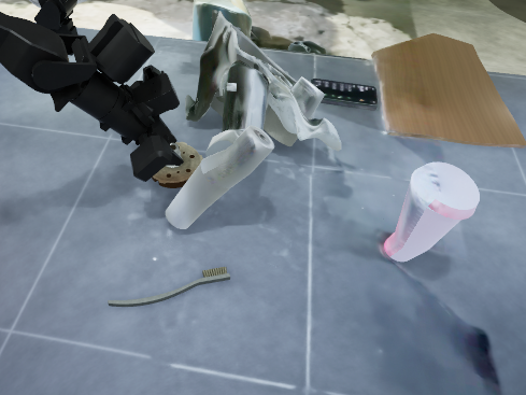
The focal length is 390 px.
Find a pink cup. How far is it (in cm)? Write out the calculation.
Location: (416, 233)
Edge pixels: (418, 255), (454, 165)
Apparent size = √((454 − 418)² + (255 − 165)²) = 97 px
Actual size ≈ 13.4 cm
Depth = focal length × actual size / apparent size = 390 × 13.4 / 97 = 53.9 cm
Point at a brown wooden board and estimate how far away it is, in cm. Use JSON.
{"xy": [461, 98], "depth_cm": 84.8}
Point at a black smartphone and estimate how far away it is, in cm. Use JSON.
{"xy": [358, 100], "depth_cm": 83.3}
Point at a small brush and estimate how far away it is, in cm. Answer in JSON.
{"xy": [214, 273], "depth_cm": 56.5}
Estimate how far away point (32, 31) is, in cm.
45.5
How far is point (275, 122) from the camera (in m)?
0.70
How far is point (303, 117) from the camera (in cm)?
67.6
